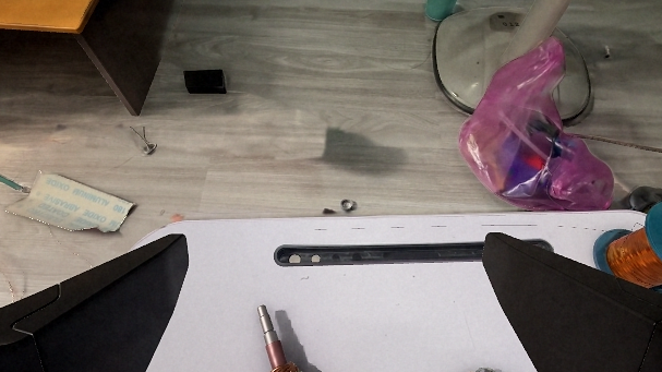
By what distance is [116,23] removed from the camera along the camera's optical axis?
0.670 metres

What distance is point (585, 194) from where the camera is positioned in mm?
558

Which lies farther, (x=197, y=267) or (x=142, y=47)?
(x=142, y=47)

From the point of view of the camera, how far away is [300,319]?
0.354 m

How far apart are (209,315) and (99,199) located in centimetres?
44.8

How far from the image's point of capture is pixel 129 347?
8.0 cm

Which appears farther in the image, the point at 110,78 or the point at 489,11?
the point at 489,11

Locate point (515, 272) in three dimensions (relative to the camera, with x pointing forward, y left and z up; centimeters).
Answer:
(9.5, -4.7, -2.2)

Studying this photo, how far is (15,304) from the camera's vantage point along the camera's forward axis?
0.065 m

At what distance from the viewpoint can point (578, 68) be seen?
811 mm

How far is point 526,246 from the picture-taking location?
0.097 m

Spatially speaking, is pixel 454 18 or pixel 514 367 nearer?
pixel 514 367

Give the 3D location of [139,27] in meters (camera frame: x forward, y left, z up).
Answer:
(0.744, 0.380, 0.314)

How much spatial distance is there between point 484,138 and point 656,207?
1.128ft

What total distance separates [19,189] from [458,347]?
761 mm

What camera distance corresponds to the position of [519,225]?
15.67 inches

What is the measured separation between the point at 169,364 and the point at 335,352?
0.476 ft
